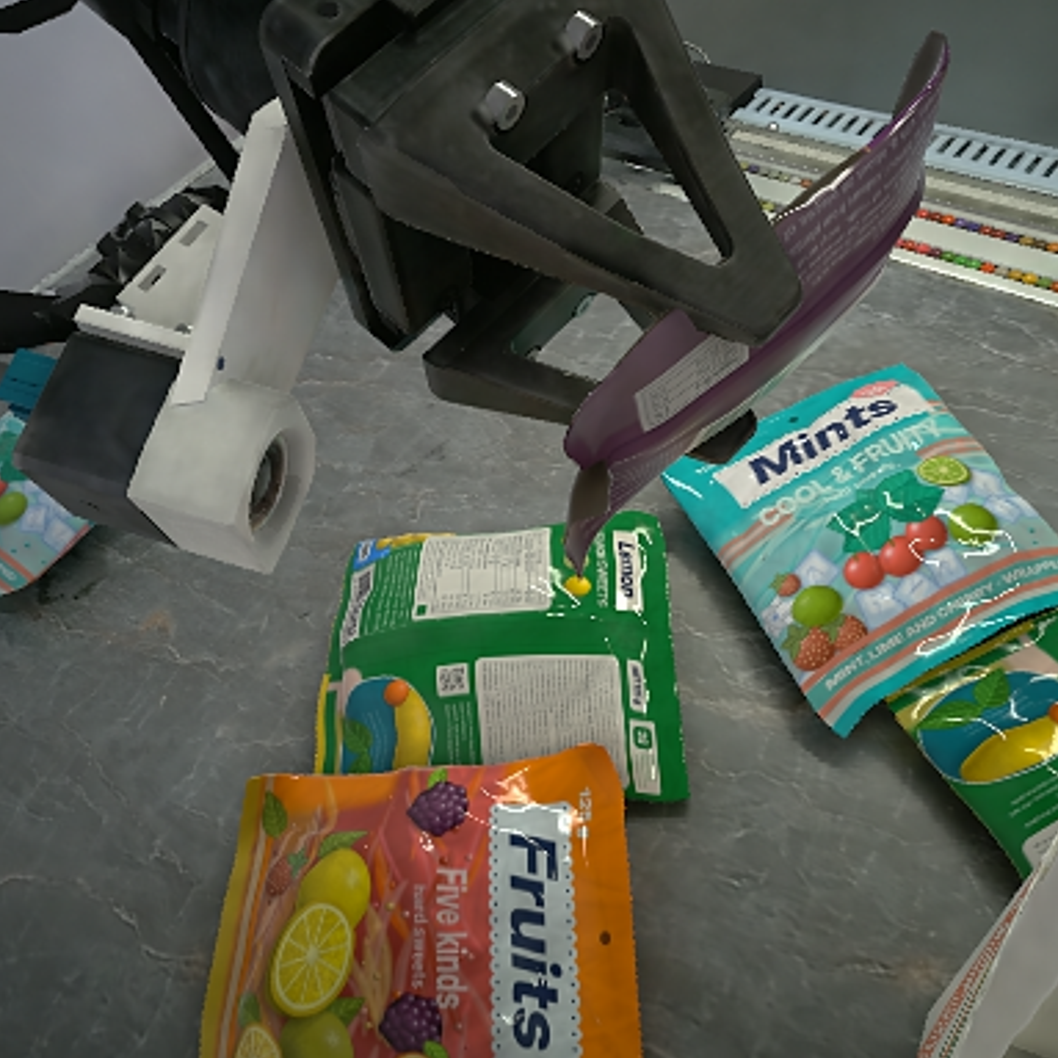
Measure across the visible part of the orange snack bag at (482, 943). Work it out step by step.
True size ≈ 15.5 cm
Opposite edges: (216, 949), (635, 941)
Size in the image = sqrt((635 - 216)^2 + (949 - 941)^2) = 419 px
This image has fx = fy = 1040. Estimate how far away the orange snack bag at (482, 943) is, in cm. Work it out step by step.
Depth = focal length * true size / size in the image = 1040 * 15.5 / 419 = 38.5 cm
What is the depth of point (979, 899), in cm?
37.3
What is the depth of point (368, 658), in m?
0.432
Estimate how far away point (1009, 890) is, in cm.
37.3
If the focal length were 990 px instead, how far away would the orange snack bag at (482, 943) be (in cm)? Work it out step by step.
Depth = focal length * true size / size in the image = 990 * 15.5 / 419 = 36.6 cm
